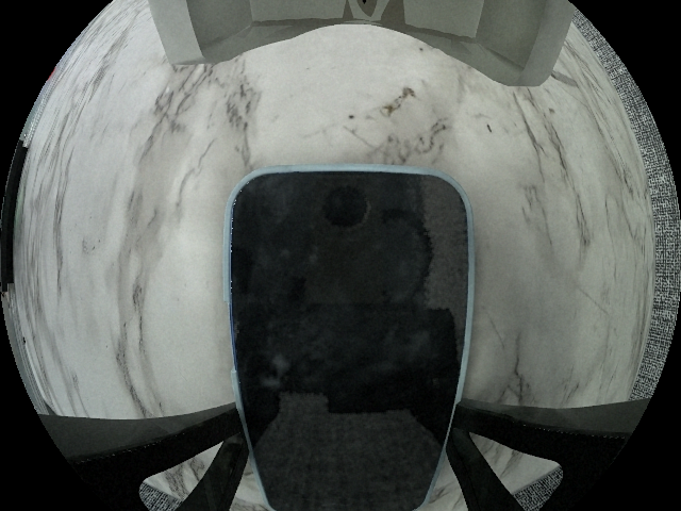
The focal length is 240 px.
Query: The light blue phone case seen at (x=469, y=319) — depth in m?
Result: 0.06 m
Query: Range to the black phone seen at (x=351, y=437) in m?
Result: 0.06 m
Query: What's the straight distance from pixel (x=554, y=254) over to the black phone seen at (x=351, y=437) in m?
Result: 0.11 m
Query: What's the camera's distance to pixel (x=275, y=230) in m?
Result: 0.06 m
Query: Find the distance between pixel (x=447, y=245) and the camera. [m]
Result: 0.06 m
